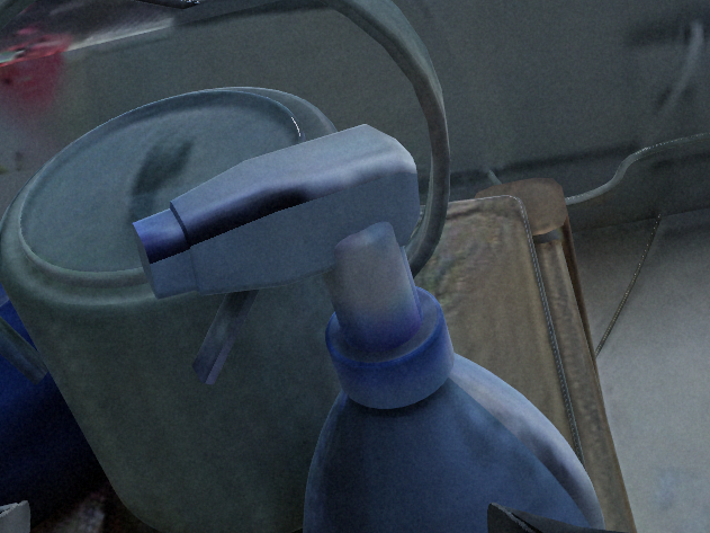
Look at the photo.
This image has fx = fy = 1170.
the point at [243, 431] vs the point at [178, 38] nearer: point at [243, 431]
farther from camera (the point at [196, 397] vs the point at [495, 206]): point at [495, 206]
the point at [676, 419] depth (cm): 90
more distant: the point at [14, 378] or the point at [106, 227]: point at [14, 378]
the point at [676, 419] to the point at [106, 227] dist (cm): 63
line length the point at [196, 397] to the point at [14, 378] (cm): 14
